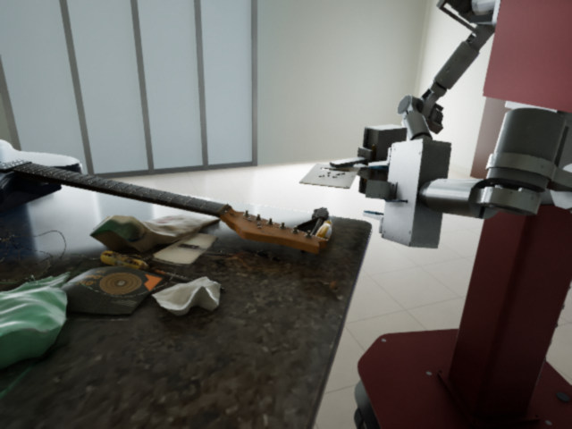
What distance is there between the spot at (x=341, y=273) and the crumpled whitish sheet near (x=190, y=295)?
Just about 24.5 centimetres.
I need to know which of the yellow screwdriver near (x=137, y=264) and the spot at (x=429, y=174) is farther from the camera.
That's the yellow screwdriver near (x=137, y=264).
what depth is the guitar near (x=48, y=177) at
It's about 79.8 centimetres away.
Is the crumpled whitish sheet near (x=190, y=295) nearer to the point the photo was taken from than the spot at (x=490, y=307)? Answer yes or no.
Yes.
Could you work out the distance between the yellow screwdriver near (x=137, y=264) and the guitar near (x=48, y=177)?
That's roughly 32.2 centimetres.
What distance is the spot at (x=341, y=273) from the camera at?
Depth: 65.9 centimetres.
